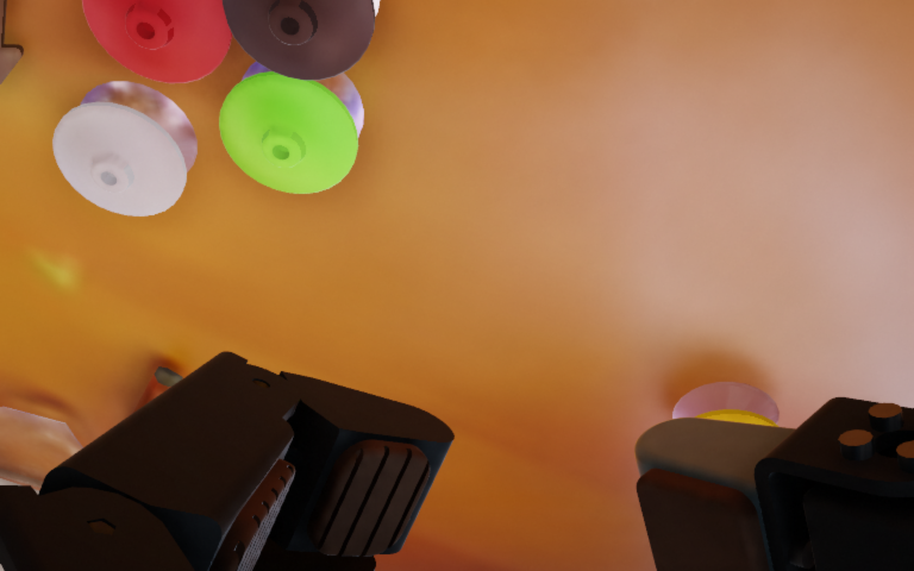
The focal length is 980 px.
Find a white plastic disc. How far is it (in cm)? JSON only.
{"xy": [99, 148], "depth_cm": 17.6}
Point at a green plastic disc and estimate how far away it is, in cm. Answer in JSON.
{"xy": [296, 135], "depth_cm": 16.8}
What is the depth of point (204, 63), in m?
0.163
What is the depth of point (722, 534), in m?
0.129
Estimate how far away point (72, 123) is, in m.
0.175
